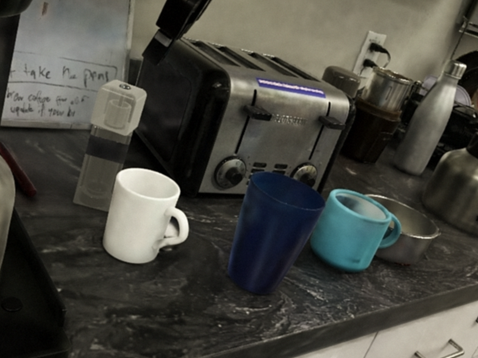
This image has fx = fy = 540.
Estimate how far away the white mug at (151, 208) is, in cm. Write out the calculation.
True size ≈ 10.3 cm
Opposite edges: (139, 263), (159, 173)
Size in pixels = sqrt((159 - 139)^2 + (263 - 173)^2) = 92 px
Distance from the camera = focal length * true size / size in pixels = 540 * 10.3 / 92 = 60.5 cm
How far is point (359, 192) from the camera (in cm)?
100.6
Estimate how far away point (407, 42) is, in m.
1.452
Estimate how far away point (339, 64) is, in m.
1.345
